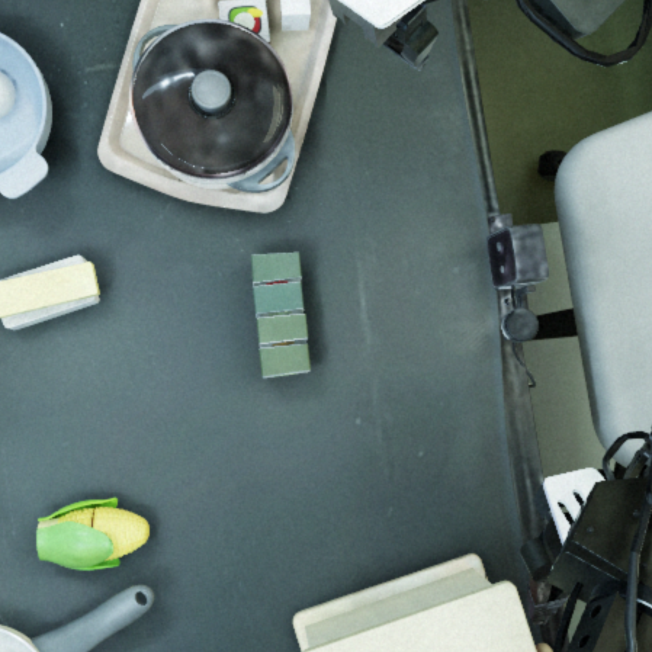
<question>depth from camera for pixel (98, 125)
Report lengths in inches.</question>
<answer>29.3</answer>
<question>In three-dimensional space, how far apart are pixel (211, 63) and the dark pot lid at (202, 96) in inches?</question>
<answer>1.3</answer>
<question>Find the distance between pixel (368, 89) and pixel (2, 405). Report lengths in inches.</question>
<answer>14.9</answer>
<question>Pixel (90, 495) and pixel (148, 308): distance in inches?</question>
<answer>5.8</answer>
<question>Say the depth of pixel (368, 89). Report lengths in inches.</question>
<answer>29.8</answer>
<question>What's the range from the camera to pixel (459, 616) in inches?</question>
<answer>24.4</answer>
